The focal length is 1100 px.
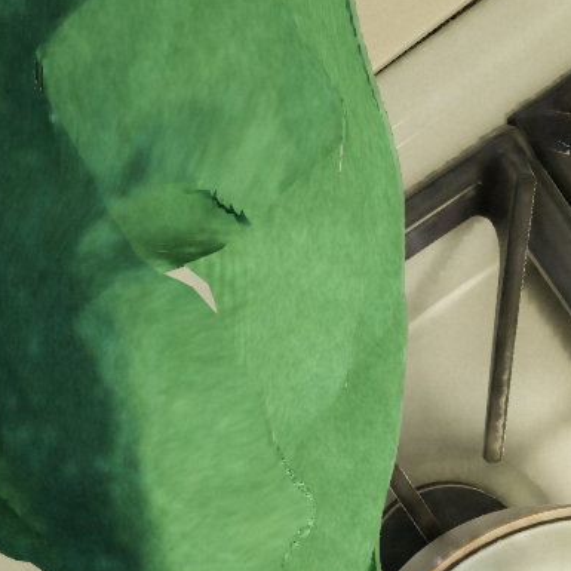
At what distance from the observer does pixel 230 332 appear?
0.165 metres

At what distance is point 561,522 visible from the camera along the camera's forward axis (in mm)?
341

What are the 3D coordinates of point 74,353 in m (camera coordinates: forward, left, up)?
(0.161, 0.031, -0.010)

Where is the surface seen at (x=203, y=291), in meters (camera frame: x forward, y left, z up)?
(0.423, 0.031, -0.002)

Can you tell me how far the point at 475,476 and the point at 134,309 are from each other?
1.042 ft

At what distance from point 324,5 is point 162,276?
0.078 meters

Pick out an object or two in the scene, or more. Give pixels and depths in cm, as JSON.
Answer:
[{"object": "green towel", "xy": [178, 445], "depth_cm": 15.3}, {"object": "burner grate", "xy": [537, 230], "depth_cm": 42.8}]

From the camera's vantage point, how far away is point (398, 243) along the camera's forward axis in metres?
0.248

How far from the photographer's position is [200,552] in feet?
0.494

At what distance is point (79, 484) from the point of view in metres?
0.157

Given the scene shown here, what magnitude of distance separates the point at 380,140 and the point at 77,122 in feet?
0.245

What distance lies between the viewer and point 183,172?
6.92 inches

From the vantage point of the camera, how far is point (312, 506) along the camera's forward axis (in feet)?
0.576

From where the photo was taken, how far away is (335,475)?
22.4 centimetres
